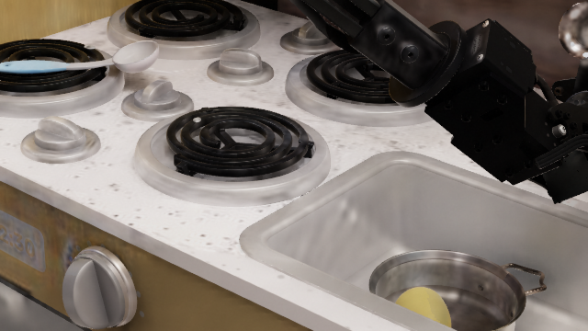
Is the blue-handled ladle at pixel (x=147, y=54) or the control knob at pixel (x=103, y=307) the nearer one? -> The control knob
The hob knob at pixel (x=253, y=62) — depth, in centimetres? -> 91.0 cm
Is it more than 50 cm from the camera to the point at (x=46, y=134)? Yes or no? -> Yes
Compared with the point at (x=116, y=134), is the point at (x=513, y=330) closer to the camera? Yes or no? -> Yes
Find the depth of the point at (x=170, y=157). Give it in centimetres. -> 76.2 cm
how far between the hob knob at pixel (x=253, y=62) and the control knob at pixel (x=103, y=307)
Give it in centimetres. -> 27.4 cm
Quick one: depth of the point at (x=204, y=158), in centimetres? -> 73.8 cm
